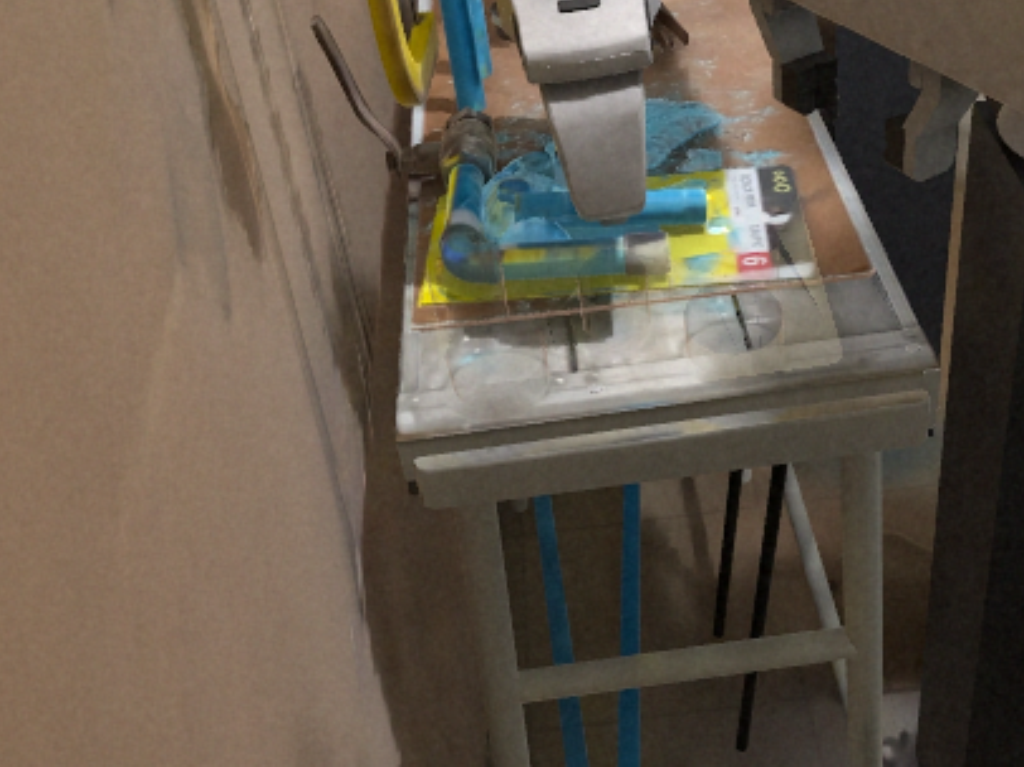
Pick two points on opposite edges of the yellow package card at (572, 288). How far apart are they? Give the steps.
Physical size ≈ 22.4 cm
Opposite edges: (406, 311), (814, 256)
Size in the image = √((814 - 406)² + (311 - 256)²) = 412 px
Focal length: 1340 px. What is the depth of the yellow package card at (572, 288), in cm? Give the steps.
Distance = focal length · physical size / size in the image = 1340 · 22.4 / 412 = 72.9 cm
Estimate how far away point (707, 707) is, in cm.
145.2
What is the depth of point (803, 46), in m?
0.470
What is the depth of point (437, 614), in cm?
118.2
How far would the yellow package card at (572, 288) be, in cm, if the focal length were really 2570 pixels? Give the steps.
Distance = focal length · physical size / size in the image = 2570 · 22.4 / 412 = 139.7 cm
